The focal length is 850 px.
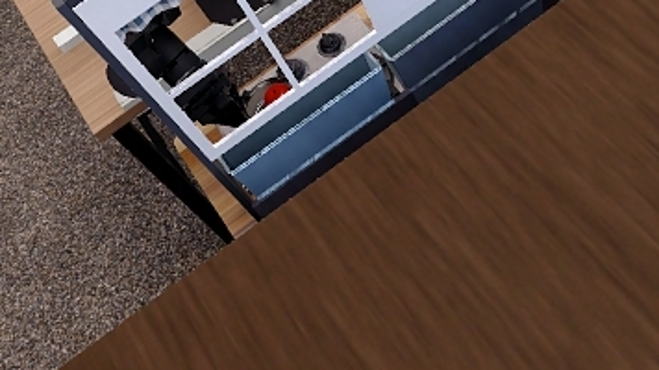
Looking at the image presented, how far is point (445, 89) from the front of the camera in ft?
3.281

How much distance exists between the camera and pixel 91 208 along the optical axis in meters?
2.115

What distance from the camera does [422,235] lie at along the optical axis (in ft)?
3.011

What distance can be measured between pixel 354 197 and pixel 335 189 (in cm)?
2.6

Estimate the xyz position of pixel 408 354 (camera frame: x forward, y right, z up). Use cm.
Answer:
(85.9, 8.0, -17.2)

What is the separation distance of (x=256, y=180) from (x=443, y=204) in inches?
12.47

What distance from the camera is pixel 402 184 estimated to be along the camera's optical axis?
958mm

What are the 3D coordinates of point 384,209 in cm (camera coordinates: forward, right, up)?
(95.0, 6.2, -2.8)

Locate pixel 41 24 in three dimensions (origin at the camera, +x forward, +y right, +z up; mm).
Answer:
(1661, -538, 301)

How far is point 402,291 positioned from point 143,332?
0.302 meters

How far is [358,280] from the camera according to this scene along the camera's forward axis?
0.919 metres

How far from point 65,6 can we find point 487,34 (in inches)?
23.19

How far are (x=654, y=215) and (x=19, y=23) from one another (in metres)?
2.150

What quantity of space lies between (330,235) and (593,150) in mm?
304

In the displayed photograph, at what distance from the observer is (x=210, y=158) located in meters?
1.072

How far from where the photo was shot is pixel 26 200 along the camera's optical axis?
86.47 inches

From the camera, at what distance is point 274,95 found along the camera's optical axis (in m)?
1.269

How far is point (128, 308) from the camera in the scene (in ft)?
6.359
